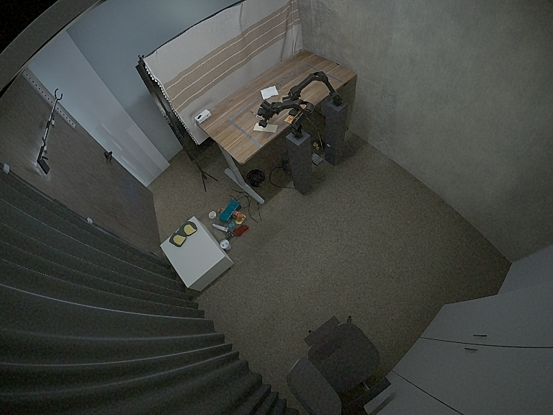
Can you tell how far the teal box located at [234, 205] is from the camera, in meters?
Approximately 2.70m.
i need the depth for the point at [181, 164]
Measure in meters.
Approximately 3.16m.
how far away is the white box located at [201, 264] from the camera in this shot
Measure in meters.
Approximately 2.26m.
distance from camera to the point at [322, 93], in meters?
Approximately 2.15m.
What's the z-distance of the point at [523, 105] from the camera, in meters?
Approximately 1.08m.
what is distance between the white box located at [201, 264] and the teal box located at [234, 205]
Measure in meters.
Approximately 0.74m.
What depth would a depth sensor at the camera report for the point at [366, 78], in meters?
Approximately 2.18m.
